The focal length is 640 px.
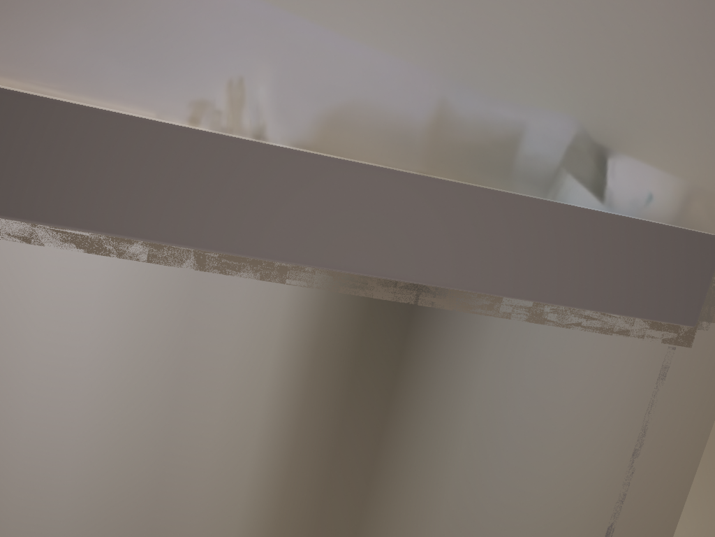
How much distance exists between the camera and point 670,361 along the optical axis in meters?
0.819

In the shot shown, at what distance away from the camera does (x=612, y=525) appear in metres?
0.863

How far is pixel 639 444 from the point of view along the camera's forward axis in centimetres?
84.0

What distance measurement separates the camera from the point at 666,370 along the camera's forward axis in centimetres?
82.1

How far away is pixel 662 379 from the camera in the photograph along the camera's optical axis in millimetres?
823

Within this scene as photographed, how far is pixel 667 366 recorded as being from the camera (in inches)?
32.28

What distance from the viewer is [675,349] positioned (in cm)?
81.6

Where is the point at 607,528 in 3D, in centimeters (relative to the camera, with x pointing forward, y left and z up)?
(86.3, -33.9, -35.1)

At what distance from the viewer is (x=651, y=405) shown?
82.9cm

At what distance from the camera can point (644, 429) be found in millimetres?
836
